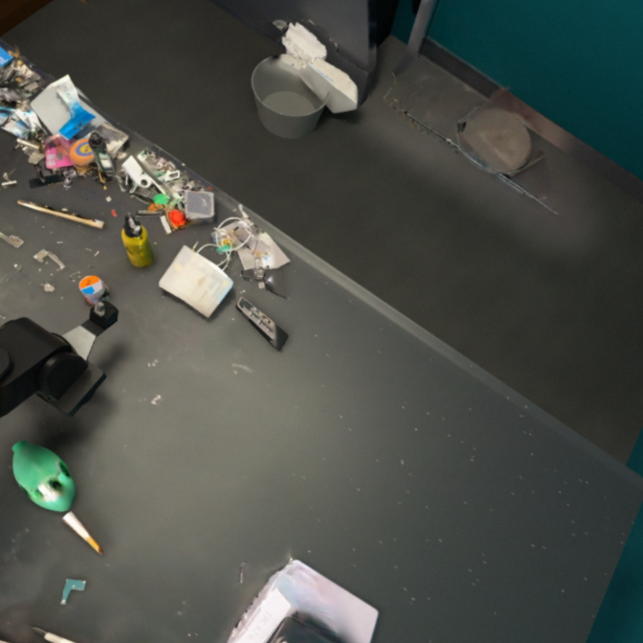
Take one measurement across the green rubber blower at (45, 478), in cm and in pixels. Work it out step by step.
Real size ~ 10.7 cm
Edge pixels: (12, 446), (72, 505)
Size in pixels = sqrt((72 - 12)**2 + (505 - 446)**2) = 84 px
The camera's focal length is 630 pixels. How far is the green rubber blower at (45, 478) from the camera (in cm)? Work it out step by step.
Depth = focal length * real size / size in pixels = 630 * 10.7 / 84 = 80.2 cm
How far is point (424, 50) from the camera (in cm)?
227.2
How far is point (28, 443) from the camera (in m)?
0.820
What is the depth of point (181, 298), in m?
0.944
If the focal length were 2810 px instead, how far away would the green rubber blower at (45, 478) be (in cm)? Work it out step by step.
Depth = focal length * real size / size in pixels = 2810 * 10.7 / 84 = 357.9 cm
